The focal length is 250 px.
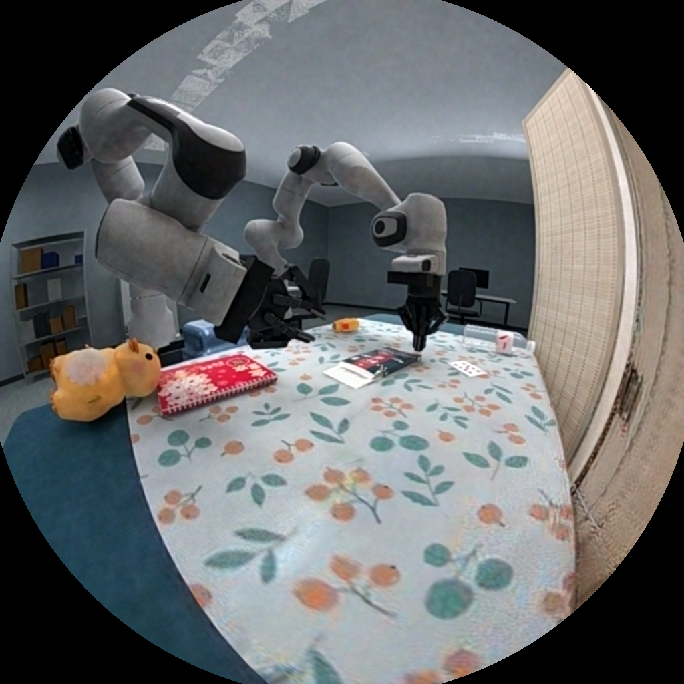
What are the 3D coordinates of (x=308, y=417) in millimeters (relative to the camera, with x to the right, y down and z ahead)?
(-46, 104, 322)

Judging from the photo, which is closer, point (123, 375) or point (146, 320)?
point (123, 375)

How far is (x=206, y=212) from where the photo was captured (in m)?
0.24

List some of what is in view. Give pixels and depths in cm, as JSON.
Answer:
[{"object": "red desk calendar", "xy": [173, 390], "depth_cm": 33.3}, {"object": "yellow plush toy", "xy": [84, 379], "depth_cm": 20.0}, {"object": "dark flat box", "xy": [379, 365], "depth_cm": 47.5}, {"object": "clear plastic water bottle", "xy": [520, 343], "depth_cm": 55.3}]

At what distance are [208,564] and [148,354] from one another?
32.0cm

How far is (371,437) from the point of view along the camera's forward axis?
28.2 cm

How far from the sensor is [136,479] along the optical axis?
6.49 inches

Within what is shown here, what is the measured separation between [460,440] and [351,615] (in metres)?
0.23

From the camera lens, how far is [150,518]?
129 millimetres

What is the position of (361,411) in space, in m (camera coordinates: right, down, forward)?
(0.028, 0.100, 0.340)

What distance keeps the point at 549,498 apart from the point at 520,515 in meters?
0.05

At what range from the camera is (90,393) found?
20.4 cm

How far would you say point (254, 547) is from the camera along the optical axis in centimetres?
13.2

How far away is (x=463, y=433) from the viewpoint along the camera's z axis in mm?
276

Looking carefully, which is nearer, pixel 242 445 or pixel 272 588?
pixel 272 588

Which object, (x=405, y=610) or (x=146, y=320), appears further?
(x=146, y=320)

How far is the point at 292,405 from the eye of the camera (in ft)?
1.16

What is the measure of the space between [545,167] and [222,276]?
1119 mm
